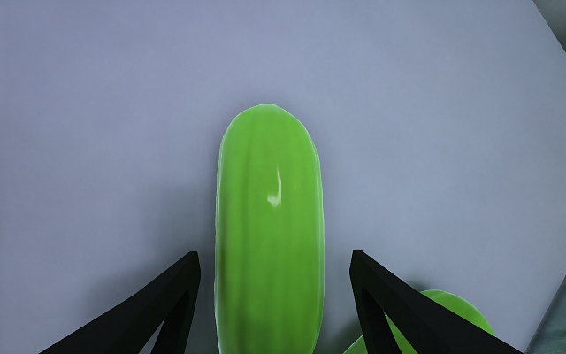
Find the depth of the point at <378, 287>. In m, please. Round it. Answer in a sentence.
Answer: The distance from the camera to the point at <378, 287> is 0.08 m.
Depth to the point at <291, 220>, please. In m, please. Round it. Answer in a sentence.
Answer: From the lens, the point at <291, 220> is about 0.09 m away.
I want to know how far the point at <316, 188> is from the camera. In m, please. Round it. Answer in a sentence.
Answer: The distance between the lens and the point at <316, 188> is 0.09 m.
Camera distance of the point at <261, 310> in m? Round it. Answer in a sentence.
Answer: Relative to the camera, the point at <261, 310> sits at a depth of 0.08 m.
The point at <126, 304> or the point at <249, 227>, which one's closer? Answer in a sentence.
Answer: Weighing the point at <249, 227> against the point at <126, 304> for camera distance, the nearer is the point at <126, 304>.
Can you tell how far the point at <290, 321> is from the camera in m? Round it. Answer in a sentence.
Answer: The range from the camera to the point at <290, 321> is 0.09 m.
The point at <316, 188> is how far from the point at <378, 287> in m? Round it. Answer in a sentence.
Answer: Between the point at <378, 287> and the point at <316, 188>, the distance is 0.04 m.
